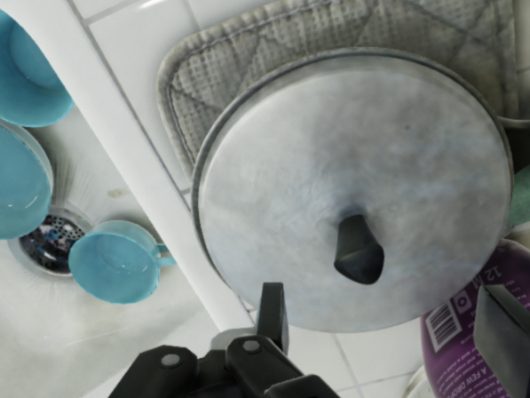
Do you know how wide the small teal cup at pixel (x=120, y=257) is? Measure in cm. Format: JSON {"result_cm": 9.9}
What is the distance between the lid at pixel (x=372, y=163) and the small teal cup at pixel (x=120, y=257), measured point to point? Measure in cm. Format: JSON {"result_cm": 44.5}
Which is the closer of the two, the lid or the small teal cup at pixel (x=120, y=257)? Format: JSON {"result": "lid"}
